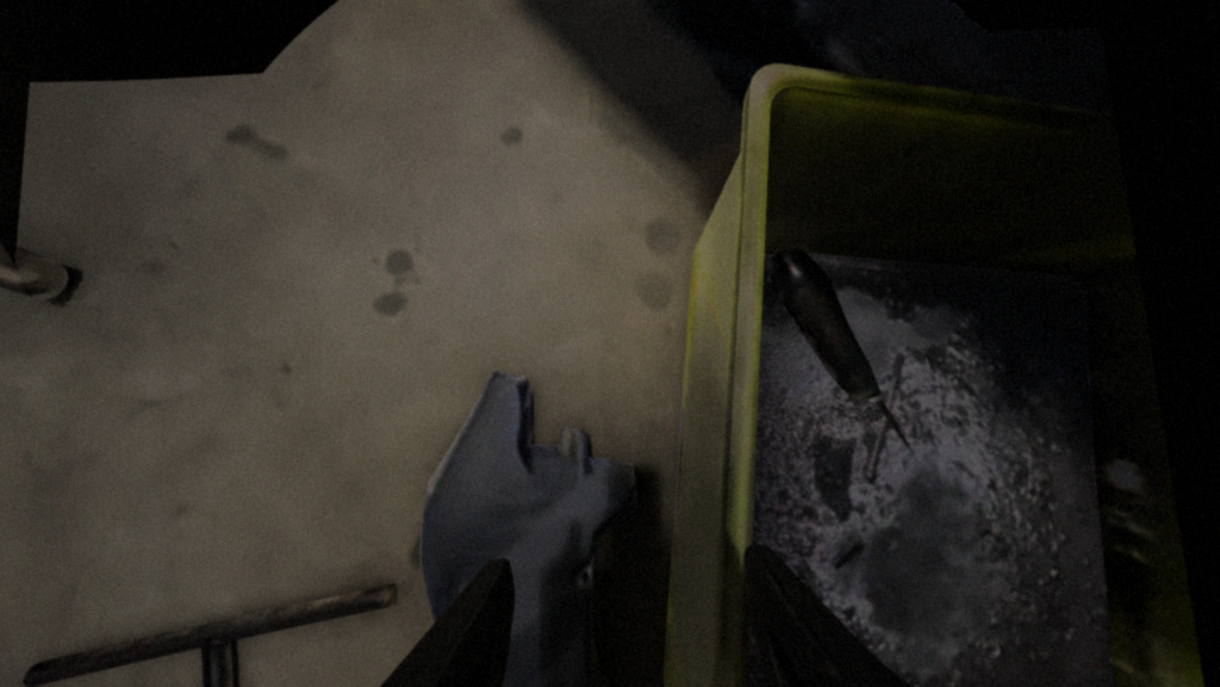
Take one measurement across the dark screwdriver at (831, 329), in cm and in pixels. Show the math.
Real size ≈ 13.1 cm
Edge pixels: (780, 251), (876, 397)
Apparent size = √((876 − 780)² + (397 − 251)²) = 175 px
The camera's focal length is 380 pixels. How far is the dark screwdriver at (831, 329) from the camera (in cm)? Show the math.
Distance = focal length × real size / apparent size = 380 × 13.1 / 175 = 28.4 cm
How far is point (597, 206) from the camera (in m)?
0.320
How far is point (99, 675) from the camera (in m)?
0.252
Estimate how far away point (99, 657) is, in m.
0.242
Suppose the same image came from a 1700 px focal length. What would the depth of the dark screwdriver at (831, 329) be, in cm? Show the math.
Distance = focal length × real size / apparent size = 1700 × 13.1 / 175 = 127.3 cm
